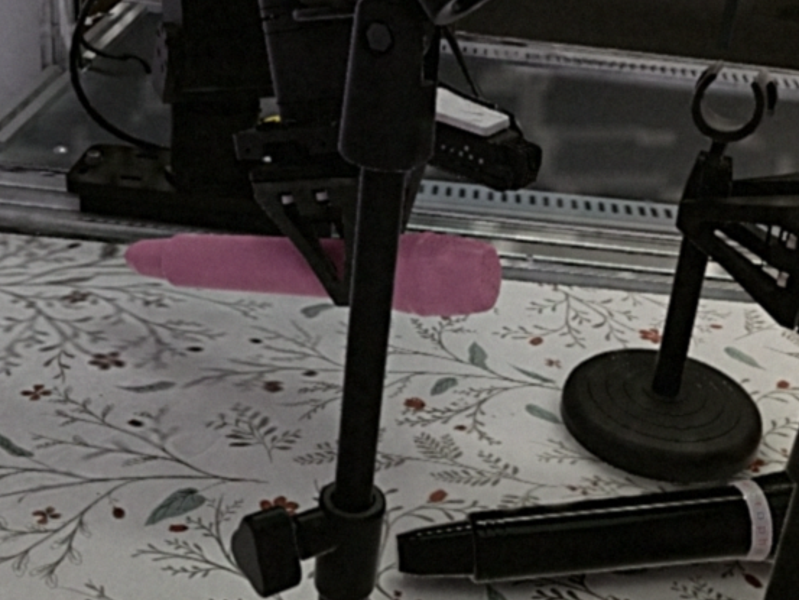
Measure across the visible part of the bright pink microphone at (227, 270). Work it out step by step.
Real size ≈ 3.2 cm
Endpoints: (226, 290), (230, 235)
Size in pixels = √((230 − 226)² + (290 − 235)²) = 55 px
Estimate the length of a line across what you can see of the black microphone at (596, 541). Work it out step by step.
Real size ≈ 3.3 cm
Endpoints: (591, 498), (601, 570)
Size in pixels = √((601 − 591)² + (570 − 498)²) = 73 px
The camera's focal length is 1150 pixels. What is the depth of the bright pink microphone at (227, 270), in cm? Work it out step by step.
Depth = focal length × real size / size in pixels = 1150 × 3.2 / 55 = 66.9 cm
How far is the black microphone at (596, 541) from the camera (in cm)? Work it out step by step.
Depth = focal length × real size / size in pixels = 1150 × 3.3 / 73 = 52.0 cm
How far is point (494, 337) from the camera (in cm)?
73.0
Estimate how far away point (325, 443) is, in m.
0.62
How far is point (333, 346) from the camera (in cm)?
70.4
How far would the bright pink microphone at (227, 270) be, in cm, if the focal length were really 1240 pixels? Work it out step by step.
Depth = focal length × real size / size in pixels = 1240 × 3.2 / 55 = 72.1 cm
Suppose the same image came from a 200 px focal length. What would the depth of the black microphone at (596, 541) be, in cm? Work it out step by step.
Depth = focal length × real size / size in pixels = 200 × 3.3 / 73 = 9.0 cm
